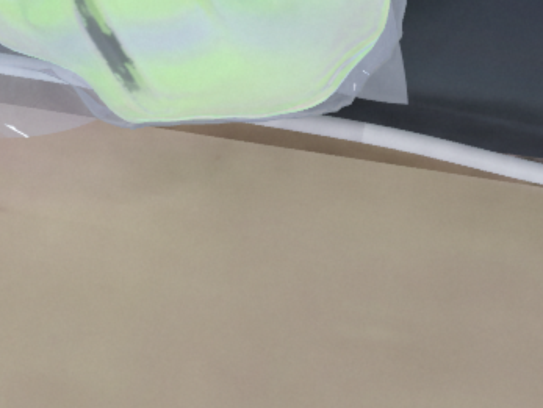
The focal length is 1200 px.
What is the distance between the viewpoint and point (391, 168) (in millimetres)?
377

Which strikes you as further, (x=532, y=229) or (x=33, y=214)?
(x=532, y=229)

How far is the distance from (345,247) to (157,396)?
0.238ft

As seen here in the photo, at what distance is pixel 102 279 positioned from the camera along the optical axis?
0.345m

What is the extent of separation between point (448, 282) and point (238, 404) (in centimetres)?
7.5

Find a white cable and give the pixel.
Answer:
(420,147)

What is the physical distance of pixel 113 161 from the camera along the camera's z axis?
0.361 metres

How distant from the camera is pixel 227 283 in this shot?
0.351 m

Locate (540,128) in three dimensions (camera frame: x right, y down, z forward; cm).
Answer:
(8.1, -2.3, 36.0)

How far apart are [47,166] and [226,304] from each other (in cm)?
6.7

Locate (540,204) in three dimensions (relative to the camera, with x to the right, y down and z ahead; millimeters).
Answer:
(86, 0, 381)

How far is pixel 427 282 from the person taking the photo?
36.2 centimetres

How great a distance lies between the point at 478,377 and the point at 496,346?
0.039 feet

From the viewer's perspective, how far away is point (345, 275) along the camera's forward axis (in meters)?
0.359

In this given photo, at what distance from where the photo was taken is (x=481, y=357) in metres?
0.355

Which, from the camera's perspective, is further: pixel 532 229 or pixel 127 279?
pixel 532 229

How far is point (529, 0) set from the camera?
316 millimetres

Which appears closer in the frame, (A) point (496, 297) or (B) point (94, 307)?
(B) point (94, 307)
